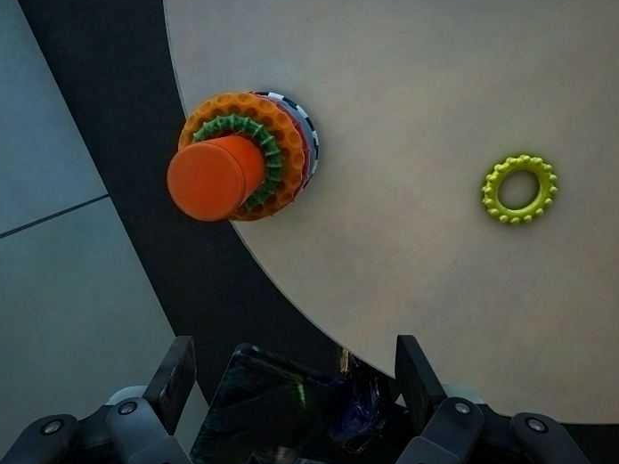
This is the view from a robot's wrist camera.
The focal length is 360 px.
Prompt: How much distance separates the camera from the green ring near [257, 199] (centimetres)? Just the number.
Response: 23.9

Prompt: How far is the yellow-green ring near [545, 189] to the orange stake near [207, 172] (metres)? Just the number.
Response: 0.330

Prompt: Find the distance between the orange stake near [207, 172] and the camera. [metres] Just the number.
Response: 0.175

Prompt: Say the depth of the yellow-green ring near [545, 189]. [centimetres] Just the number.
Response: 35.3

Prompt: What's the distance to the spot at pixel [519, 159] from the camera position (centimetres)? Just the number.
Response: 34.6

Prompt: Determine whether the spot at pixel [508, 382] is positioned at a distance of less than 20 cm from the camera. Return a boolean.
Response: False

